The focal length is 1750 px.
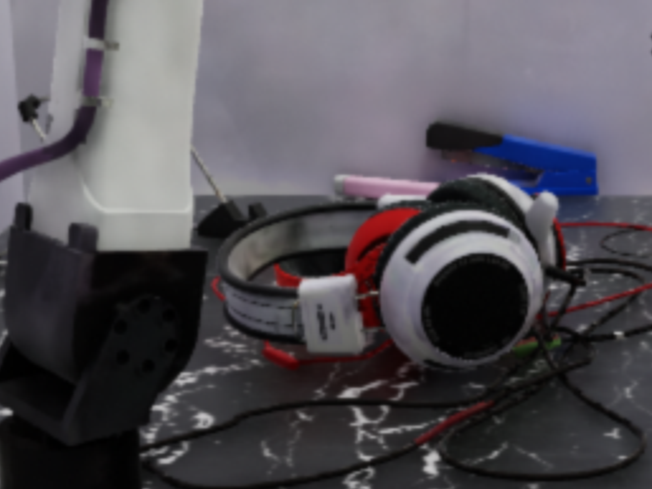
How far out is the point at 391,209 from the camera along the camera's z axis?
108.1 cm

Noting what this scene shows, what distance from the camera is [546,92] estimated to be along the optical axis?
58.64 inches

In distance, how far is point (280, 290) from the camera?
1034 mm

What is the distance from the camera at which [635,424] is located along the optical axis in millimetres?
946

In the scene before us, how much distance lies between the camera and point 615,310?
1138 mm

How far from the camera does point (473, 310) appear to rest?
1009 millimetres

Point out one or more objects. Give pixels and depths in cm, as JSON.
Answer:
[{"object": "headphone cable", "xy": [539, 343], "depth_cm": 103.9}]

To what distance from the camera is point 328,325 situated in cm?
102.6

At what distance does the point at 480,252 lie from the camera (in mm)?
999
